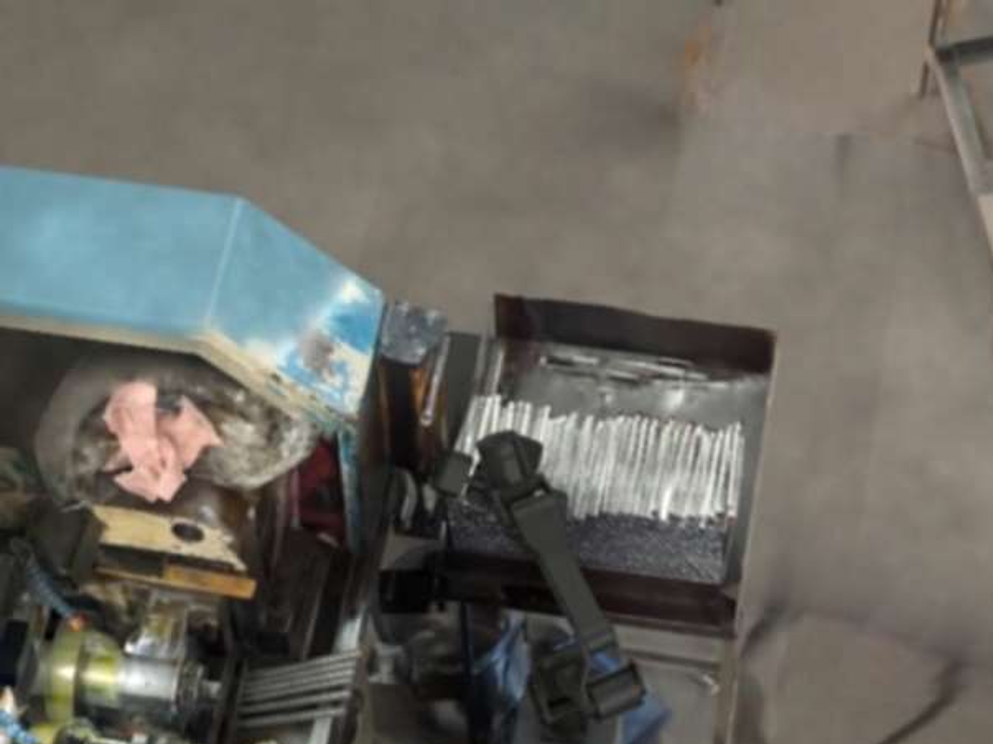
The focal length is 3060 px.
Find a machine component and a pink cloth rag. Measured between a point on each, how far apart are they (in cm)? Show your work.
Machine component: at (172, 682), depth ≈ 405.4 cm
Pink cloth rag: at (165, 446), depth ≈ 402.3 cm
Gap in the image plane ≈ 31.0 cm
Depth gap = 405.4 - 402.3 = 3.1 cm
Distance = √(gap in the image plane² + depth gap²) = √(31.0² + 3.1²) = 31.2 cm
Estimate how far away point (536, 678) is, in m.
4.205
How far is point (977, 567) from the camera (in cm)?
545.2
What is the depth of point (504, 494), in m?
4.001
